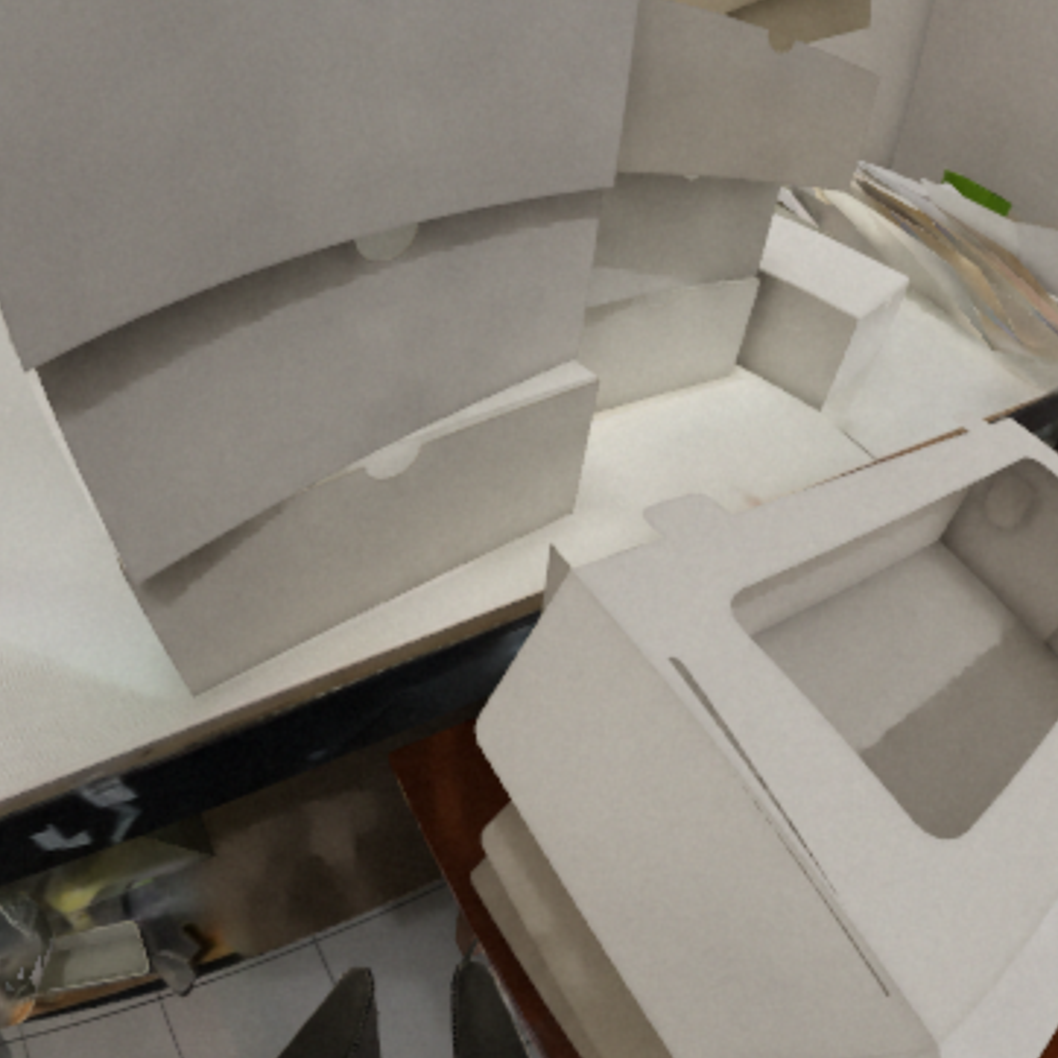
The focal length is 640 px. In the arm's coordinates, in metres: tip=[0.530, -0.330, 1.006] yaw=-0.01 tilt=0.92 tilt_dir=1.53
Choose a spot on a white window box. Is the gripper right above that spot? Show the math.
White window box: pixel (799, 892)
Where the gripper would land: (440, 1028)
Gap right in the image: about 0.063 m
Gap up in the image: about 0.013 m
Image right, in the arm's axes = (cos(yaw), sin(yaw)) = (cos(-0.01), sin(-0.01)) = (1.000, -0.010)
Image up, in the arm's axes = (-sin(yaw), cos(yaw)) = (0.010, 1.000)
Move = gap right * image right + gap up * image up = 0.063 * (1.000, -0.010) + 0.013 * (0.010, 1.000) = (0.063, 0.012) m
Goal = tip + move = (0.530, -0.330) + (0.063, 0.012) = (0.593, -0.318) m
Length of the move = sqrt(0.063^2 + 0.012^2) = 0.064 m
Lined up (within 0.02 m)? 0.064 >= 0.02, so no
